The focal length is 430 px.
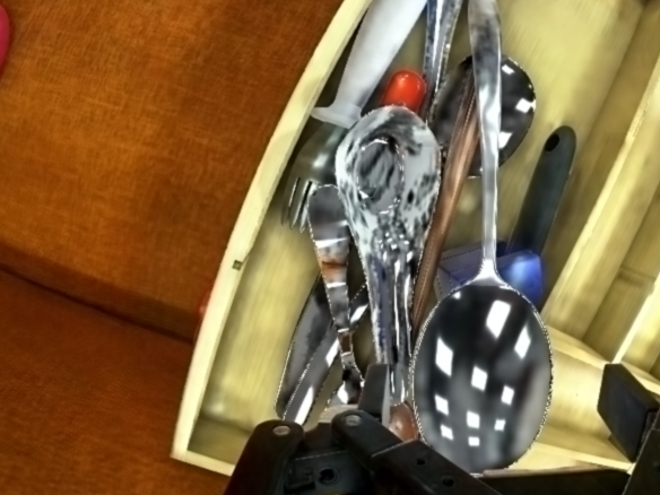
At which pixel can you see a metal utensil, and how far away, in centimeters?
[461,389], 17.2 centimeters

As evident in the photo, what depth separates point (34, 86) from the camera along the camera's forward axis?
289 mm

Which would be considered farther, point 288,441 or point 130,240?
point 130,240

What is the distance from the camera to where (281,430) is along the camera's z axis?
10.5cm

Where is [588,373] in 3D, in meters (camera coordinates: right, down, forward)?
(0.170, 0.081, 0.239)

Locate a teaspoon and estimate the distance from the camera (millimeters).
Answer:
[331, 260], 197 millimeters

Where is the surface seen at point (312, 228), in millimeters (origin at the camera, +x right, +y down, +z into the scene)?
(-8, -8, 188)

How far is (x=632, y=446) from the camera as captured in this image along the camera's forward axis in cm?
10.1

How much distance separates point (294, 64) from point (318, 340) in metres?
0.20

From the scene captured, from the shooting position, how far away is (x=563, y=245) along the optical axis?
0.20 m

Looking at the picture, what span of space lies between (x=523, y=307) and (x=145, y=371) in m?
0.26

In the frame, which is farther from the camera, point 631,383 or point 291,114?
point 291,114

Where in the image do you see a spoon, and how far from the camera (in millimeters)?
[384,159], 194 millimeters

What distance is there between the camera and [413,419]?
204 mm

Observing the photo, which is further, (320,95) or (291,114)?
(320,95)

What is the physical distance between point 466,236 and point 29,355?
293 mm

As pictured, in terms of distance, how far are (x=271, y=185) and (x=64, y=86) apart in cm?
25.1

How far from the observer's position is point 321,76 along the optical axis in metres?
0.17

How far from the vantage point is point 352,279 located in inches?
8.61

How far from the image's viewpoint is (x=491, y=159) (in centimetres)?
16.5
